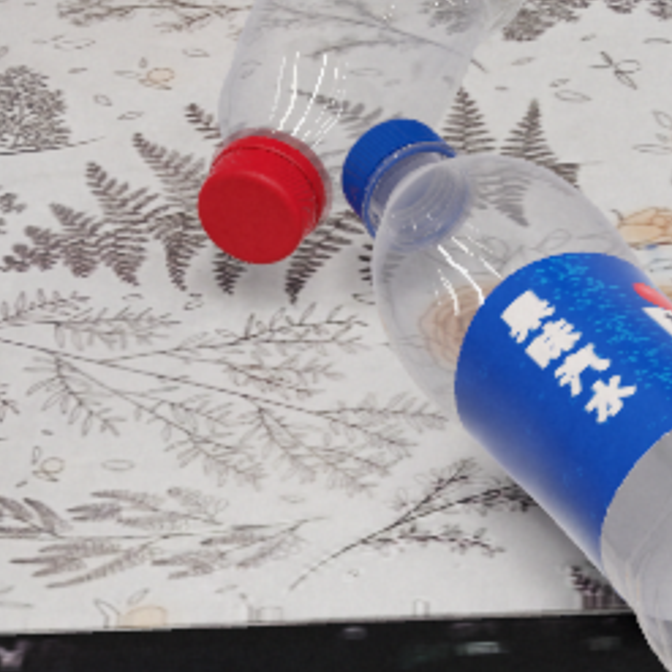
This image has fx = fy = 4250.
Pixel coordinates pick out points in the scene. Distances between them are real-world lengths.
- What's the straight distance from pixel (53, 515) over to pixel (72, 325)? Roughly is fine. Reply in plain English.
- Roughly 8 cm in a straight line.
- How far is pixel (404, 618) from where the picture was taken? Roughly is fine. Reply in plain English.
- The depth is 100 cm.
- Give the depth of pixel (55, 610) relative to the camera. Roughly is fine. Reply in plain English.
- The depth is 101 cm.
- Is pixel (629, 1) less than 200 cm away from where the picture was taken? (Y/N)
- Y.
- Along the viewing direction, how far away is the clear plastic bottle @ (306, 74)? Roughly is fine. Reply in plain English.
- Roughly 110 cm from the viewpoint.
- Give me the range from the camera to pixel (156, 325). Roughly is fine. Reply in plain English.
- It's 111 cm away.
